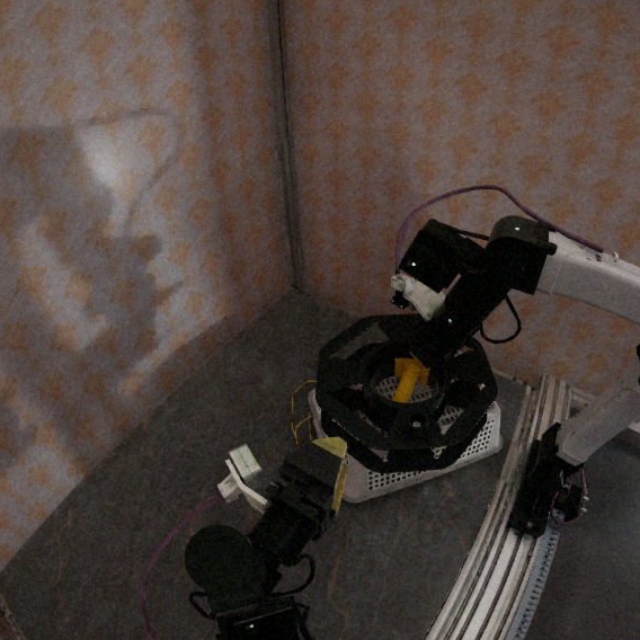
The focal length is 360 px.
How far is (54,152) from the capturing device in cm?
38.4

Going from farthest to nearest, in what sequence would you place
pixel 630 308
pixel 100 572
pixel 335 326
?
pixel 335 326 > pixel 100 572 > pixel 630 308

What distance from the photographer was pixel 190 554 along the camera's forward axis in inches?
8.76

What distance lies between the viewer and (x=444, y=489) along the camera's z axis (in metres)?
0.561

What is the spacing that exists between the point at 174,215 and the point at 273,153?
1.032 ft

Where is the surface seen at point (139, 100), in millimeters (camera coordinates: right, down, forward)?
(-303, -368, 463)

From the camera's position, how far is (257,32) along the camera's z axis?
0.582 meters

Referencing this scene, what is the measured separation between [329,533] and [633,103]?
0.899 meters

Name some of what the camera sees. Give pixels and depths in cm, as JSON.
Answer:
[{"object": "black cable reel", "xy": [371, 367], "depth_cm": 54.3}]

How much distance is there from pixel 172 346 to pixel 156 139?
0.437 metres

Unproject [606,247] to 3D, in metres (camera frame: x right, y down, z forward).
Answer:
(0.542, -0.152, 0.513)

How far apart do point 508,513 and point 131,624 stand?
0.697m

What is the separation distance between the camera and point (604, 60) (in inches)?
13.13

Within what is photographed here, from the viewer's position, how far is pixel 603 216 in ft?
1.604

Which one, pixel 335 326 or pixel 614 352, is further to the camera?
pixel 335 326

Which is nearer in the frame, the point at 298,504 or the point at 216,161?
the point at 298,504

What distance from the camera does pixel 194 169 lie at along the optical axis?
0.624 m

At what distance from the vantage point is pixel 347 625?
0.393 meters
